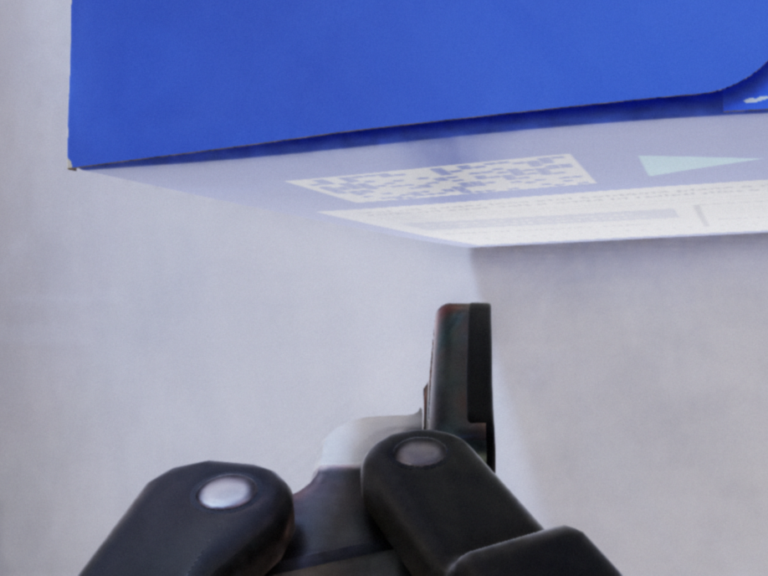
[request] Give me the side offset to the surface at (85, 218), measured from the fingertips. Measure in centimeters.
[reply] Just about 10.8 centimeters left.
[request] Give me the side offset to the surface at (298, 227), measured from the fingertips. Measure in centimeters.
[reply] Just about 6.4 centimeters left.
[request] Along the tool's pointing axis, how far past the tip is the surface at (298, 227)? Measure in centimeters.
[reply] The surface at (298, 227) is 6.4 centimeters ahead.
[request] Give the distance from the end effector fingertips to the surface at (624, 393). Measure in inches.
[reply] The fingertips are 1.9 inches from the surface at (624, 393).
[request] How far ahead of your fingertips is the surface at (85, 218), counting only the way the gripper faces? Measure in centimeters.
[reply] The surface at (85, 218) is 7.3 centimeters ahead.
